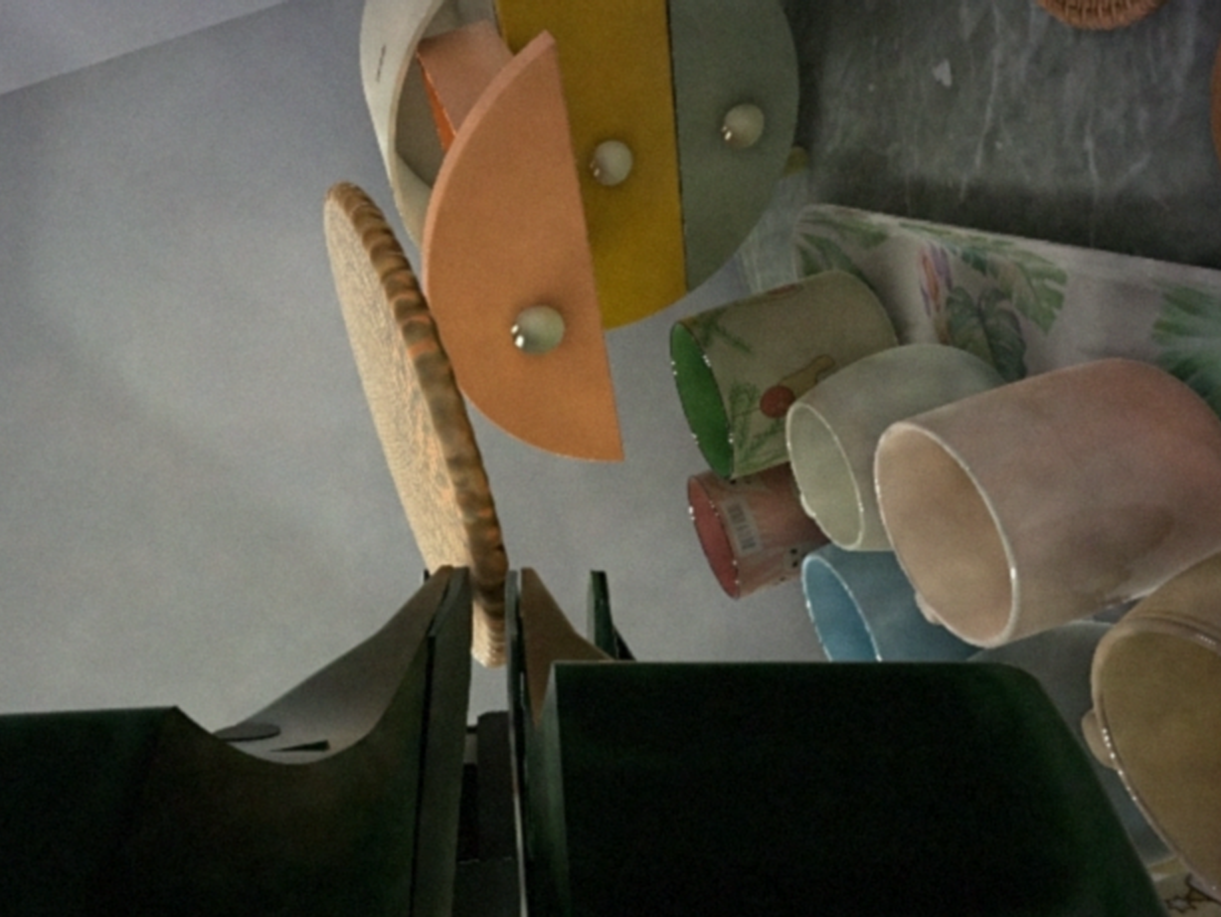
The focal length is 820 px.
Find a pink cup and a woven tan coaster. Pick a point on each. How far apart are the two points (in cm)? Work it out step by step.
Pink cup: pixel (1029, 504), depth: about 26.2 cm
Woven tan coaster: pixel (394, 359), depth: about 15.3 cm
Offset across the image: about 18.6 cm
Depth offset = 26.2 - 15.3 = 10.9 cm
Total distance = sqrt(offset across the image^2 + depth offset^2) = sqrt(18.6^2 + 10.9^2) = 21.6 cm
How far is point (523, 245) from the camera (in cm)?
34.8
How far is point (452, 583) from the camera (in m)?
0.14
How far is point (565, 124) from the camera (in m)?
0.32
